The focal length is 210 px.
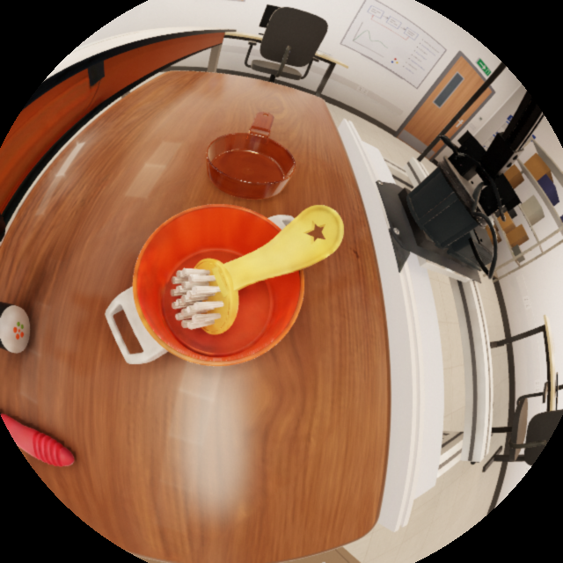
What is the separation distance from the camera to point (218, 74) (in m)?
0.311

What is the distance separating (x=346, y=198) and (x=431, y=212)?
0.330 ft

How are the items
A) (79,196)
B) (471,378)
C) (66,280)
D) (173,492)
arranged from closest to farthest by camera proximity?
(173,492)
(66,280)
(79,196)
(471,378)

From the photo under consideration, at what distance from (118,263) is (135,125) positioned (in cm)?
20.8

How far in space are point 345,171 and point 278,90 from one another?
0.293m

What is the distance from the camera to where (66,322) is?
3.60 inches

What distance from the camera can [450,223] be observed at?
0.590ft

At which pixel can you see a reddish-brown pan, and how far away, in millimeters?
[257, 172], 189 millimeters

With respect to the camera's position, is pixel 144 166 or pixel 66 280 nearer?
pixel 66 280

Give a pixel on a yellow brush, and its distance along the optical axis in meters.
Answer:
(211, 289), 0.097 meters

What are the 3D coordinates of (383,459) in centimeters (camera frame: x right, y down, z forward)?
(8.4, 14.7, 11.9)

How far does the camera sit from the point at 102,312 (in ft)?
0.344

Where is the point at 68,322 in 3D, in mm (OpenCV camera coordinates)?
(-145, 28, 92)

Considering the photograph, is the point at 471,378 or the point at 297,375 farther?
the point at 471,378

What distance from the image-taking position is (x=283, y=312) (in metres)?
0.119

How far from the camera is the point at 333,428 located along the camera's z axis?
122mm

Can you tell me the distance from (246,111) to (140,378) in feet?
1.138

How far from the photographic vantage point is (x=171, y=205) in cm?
15.0

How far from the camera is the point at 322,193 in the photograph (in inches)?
8.21
